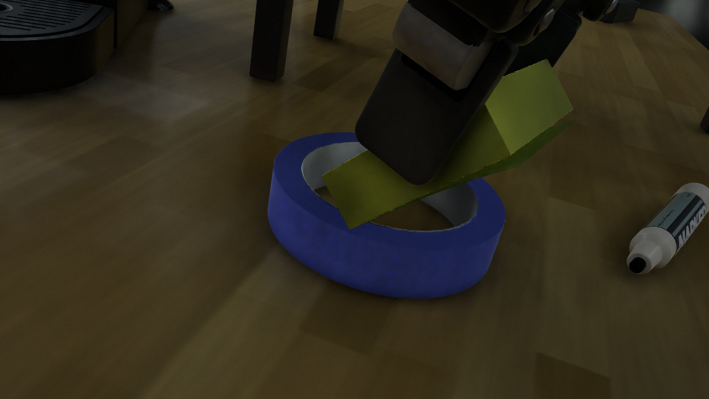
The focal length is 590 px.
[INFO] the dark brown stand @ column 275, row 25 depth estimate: 39 centimeters.
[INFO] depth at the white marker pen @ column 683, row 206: 30 centimeters.
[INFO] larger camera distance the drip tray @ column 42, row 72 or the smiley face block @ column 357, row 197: The drip tray.
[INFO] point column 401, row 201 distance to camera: 14 centimeters.
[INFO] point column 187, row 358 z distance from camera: 18 centimeters.
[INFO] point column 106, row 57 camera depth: 38 centimeters.
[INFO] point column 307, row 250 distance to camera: 22 centimeters.
